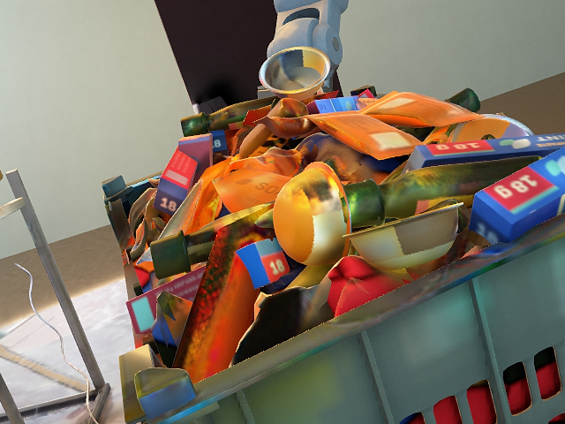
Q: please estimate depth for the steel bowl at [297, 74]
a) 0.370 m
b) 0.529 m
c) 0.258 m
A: b
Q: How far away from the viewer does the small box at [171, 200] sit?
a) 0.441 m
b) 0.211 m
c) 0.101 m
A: a
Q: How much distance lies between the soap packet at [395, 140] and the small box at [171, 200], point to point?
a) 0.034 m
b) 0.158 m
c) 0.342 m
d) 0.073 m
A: b
